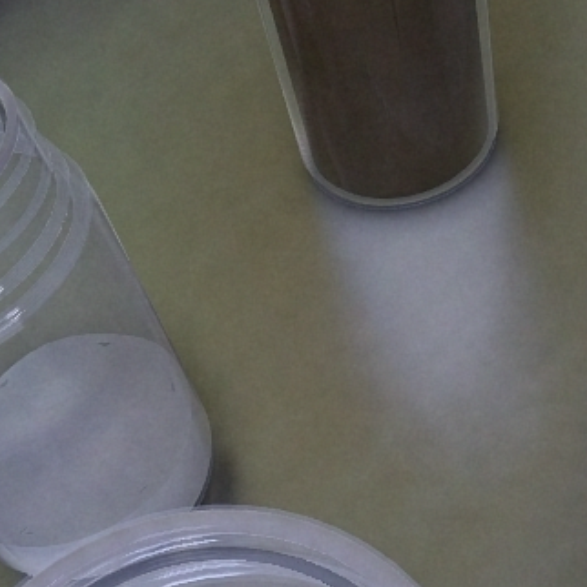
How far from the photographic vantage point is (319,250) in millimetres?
259

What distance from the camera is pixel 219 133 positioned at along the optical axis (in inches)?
11.75

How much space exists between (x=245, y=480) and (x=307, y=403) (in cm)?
2.2

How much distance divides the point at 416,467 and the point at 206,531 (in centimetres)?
13.1

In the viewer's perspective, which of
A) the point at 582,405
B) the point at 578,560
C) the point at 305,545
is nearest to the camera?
the point at 305,545

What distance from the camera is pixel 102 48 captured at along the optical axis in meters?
0.34

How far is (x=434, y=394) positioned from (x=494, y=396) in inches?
0.50

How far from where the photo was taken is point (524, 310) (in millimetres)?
232

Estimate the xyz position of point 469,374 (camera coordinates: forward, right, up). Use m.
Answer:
(0.224, 0.037, -0.017)

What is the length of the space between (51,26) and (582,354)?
218 millimetres

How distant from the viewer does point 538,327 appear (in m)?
0.23

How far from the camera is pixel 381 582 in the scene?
7.9 cm

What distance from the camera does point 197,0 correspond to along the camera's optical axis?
34.6 centimetres

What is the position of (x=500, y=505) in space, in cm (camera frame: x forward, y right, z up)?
(20.1, 4.0, -4.1)

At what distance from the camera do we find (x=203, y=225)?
27.5 centimetres

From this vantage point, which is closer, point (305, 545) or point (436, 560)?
point (305, 545)

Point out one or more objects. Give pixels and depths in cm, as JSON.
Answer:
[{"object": "clear jar", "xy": [39, 431], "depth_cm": 17.4}]

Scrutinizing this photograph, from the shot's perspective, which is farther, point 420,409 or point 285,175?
point 285,175
